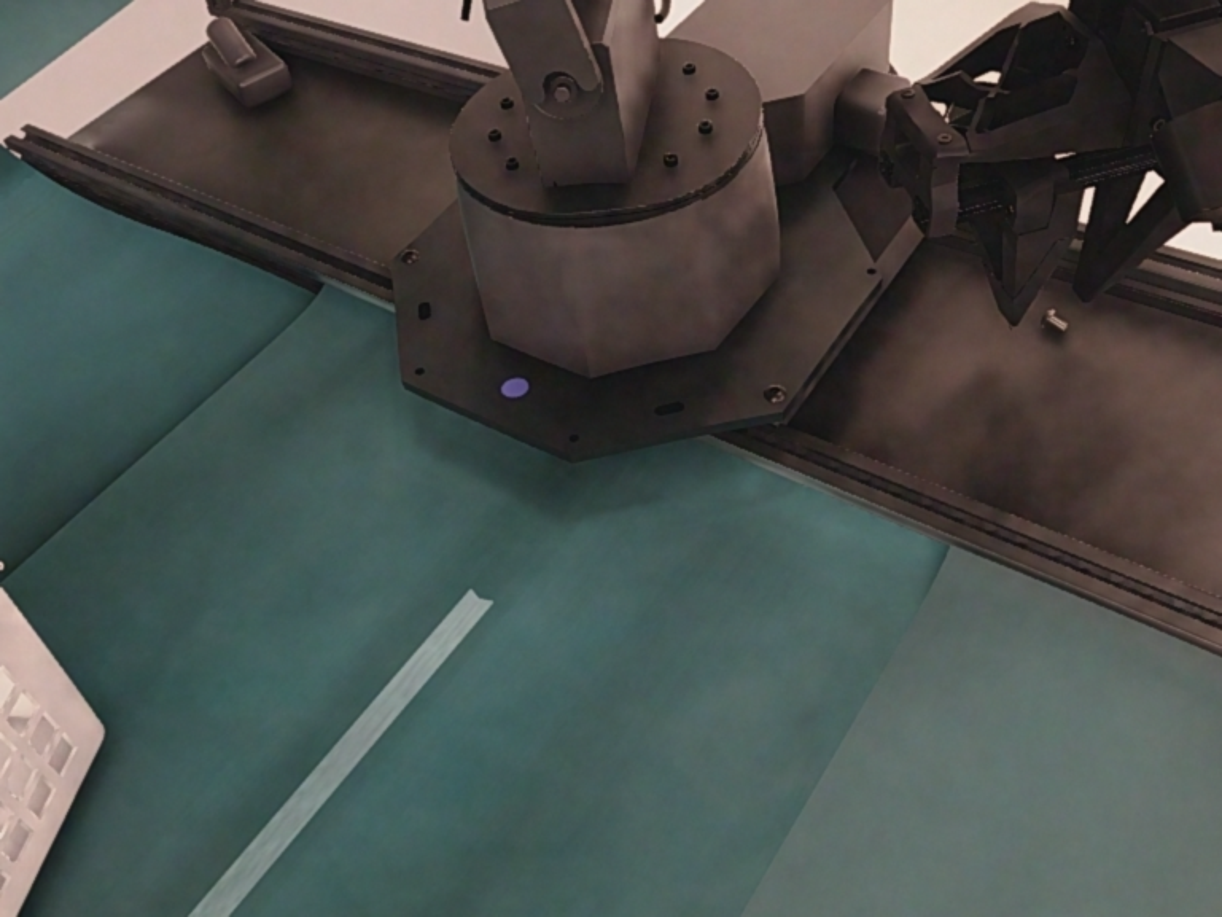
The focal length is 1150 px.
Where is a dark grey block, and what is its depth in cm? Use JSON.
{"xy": [256, 66], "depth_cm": 71.6}
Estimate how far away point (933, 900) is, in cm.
35.2
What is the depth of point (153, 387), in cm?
56.0
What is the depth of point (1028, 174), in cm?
40.5
